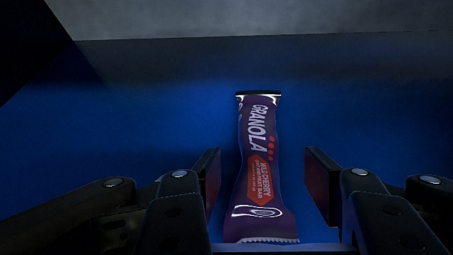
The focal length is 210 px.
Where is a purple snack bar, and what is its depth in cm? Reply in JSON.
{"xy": [263, 208], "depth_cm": 14.9}
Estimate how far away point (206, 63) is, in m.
0.30
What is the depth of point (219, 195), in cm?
17.2
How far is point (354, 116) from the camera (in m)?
0.23
